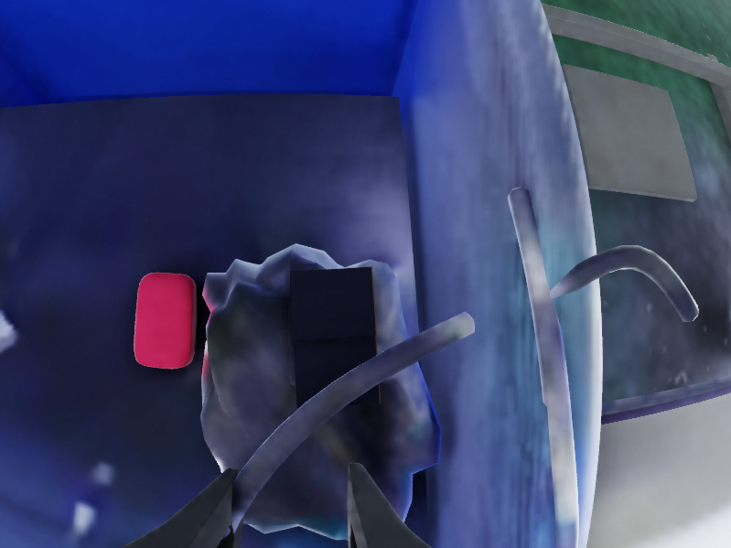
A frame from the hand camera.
In 3D, how far are the fingertips from the point at x=386, y=366?

39 mm

Tell me the sideways distance I'd have to cover to line up with the point at x=40, y=324.

left by 170 mm

How far ahead of the fingertips, along the gripper's axis, is the point at x=40, y=324?

121 mm

